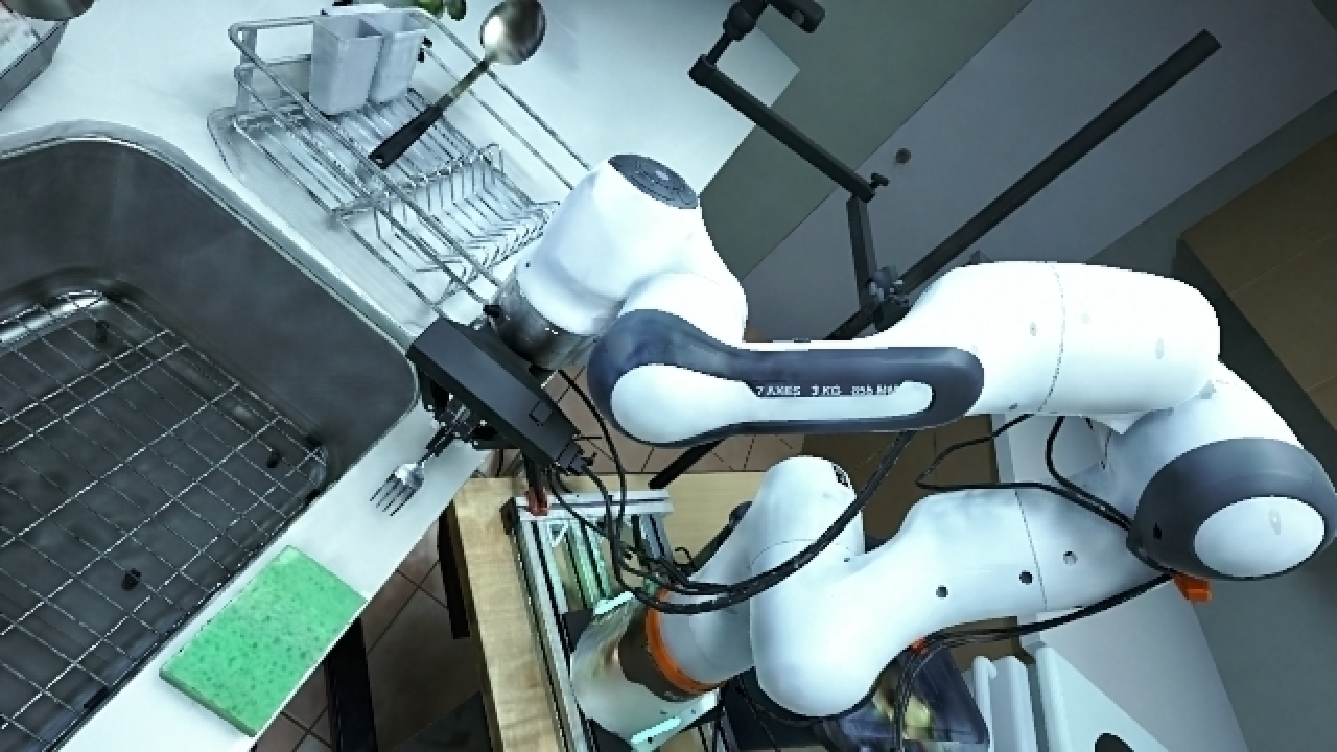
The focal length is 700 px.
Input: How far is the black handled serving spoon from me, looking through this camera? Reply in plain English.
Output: Somewhere near 94.9 centimeters.
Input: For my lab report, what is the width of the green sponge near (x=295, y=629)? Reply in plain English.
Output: Close to 7.5 centimeters.
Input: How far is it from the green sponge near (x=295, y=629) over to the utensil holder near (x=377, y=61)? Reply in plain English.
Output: I'd say 66.8 centimeters.
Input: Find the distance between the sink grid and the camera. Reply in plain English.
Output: 78.6 centimeters, roughly.
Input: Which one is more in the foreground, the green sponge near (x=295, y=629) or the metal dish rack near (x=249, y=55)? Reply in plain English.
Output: The green sponge sits closer.
